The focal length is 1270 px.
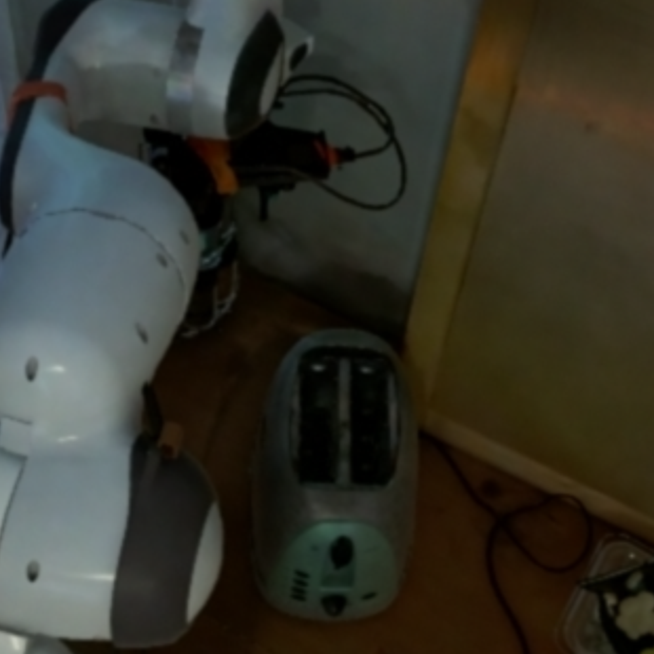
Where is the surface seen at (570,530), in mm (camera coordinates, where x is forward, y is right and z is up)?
(1418, 271, -225)

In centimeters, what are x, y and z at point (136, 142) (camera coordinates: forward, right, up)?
(155.3, -23.3, 22.6)

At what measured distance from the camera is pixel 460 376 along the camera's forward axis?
1375mm

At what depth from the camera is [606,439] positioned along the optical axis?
4.359ft

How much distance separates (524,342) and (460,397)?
138 mm

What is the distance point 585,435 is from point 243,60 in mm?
611

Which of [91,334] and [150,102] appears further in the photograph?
[150,102]

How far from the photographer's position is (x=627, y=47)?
0.99 meters

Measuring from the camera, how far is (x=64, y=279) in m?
0.71

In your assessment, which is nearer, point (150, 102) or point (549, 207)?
point (150, 102)

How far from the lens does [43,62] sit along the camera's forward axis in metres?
0.91

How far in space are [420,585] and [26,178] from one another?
73.0 cm

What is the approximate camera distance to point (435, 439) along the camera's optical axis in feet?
4.81

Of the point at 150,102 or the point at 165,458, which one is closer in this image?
the point at 165,458

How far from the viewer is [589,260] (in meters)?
1.17

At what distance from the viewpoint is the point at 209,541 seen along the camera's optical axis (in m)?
0.72

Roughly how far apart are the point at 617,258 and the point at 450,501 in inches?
15.78
